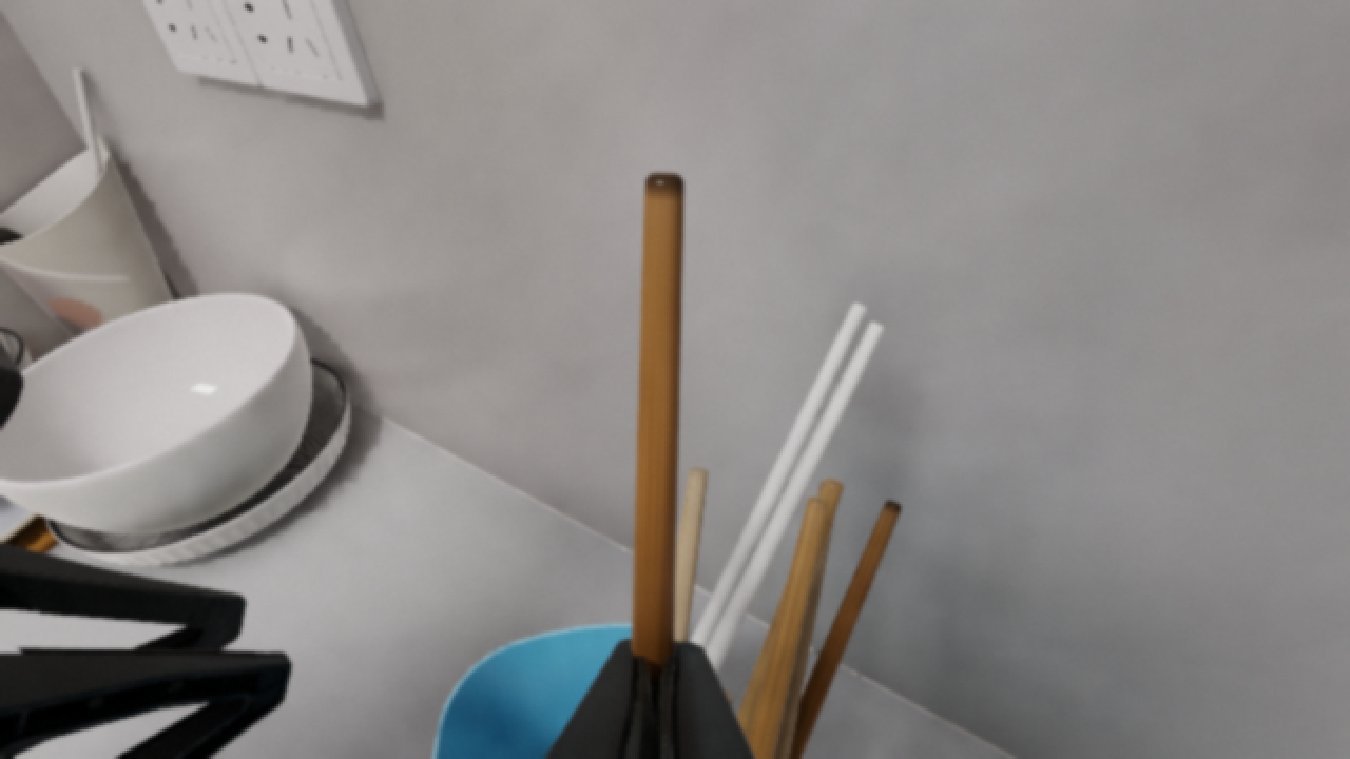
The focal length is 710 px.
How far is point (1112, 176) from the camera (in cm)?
15.9
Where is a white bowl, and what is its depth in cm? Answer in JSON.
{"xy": [121, 429], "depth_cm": 49.6}
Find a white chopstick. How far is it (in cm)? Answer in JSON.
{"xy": [701, 631], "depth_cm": 20.3}
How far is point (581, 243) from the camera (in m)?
0.280
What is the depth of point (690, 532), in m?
0.161
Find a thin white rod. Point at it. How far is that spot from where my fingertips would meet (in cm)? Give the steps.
Where the fingertips would meet: at (652, 685), depth ≈ 9.1 cm
Thin white rod: at (76, 72), depth ≈ 47.8 cm
Ahead = object depth − fingertip depth = 47.8 − 9.1 = 38.7 cm
Right of the fingertips ≈ -40.1 cm
Down from the fingertips ≈ -24.7 cm
Straight-line distance = √(ahead² + right² + down²) = √(38.7² + (-40.1)² + (-24.7)²) = 61.0 cm
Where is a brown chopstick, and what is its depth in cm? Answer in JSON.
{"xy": [654, 637], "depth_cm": 8.3}
